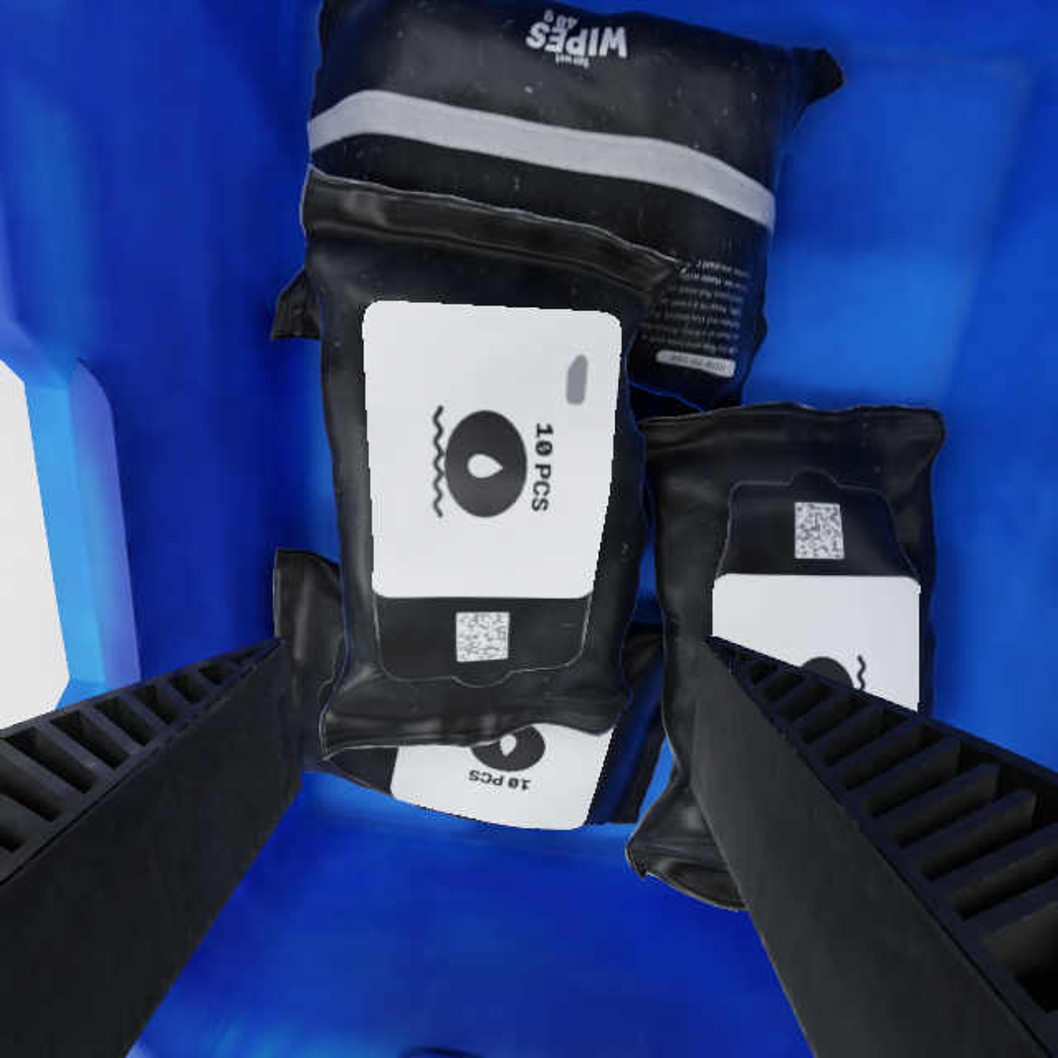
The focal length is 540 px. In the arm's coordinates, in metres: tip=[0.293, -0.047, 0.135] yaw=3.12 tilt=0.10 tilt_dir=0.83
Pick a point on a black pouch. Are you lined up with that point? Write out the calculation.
Black pouch: at (505, 516)
Going straight down, the gripper lands at: (519, 596)
Gap right in the picture ≈ -0.002 m
Gap up in the picture ≈ 0.022 m
Picture right, in the arm's axes = (cos(yaw), sin(yaw)) = (cos(3.12), sin(3.12)) = (-1.000, 0.022)
Picture up, in the arm's axes = (-sin(yaw), cos(yaw)) = (-0.022, -1.000)
Move = gap right * picture right + gap up * picture up = -0.002 * (-1.000, 0.022) + 0.022 * (-0.022, -1.000) = (0.002, -0.022) m
Target = tip + move = (0.293, -0.047) + (0.002, -0.022) = (0.295, -0.069) m
Distance to move = sqrt(0.002^2 + (-0.022)^2) = 0.022 m
Lined up (within 0.02 m)? 0.022 >= 0.02, so no
